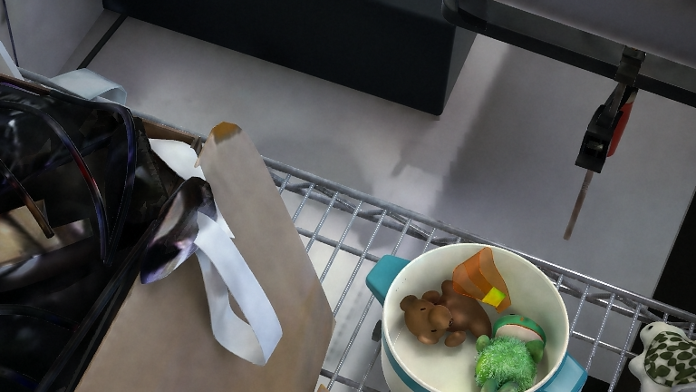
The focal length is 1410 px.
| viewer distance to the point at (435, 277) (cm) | 100.0 |
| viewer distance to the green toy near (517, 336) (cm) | 97.3 |
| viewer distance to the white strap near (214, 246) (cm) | 77.9 |
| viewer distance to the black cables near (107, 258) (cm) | 77.7 |
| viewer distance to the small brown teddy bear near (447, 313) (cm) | 97.9 |
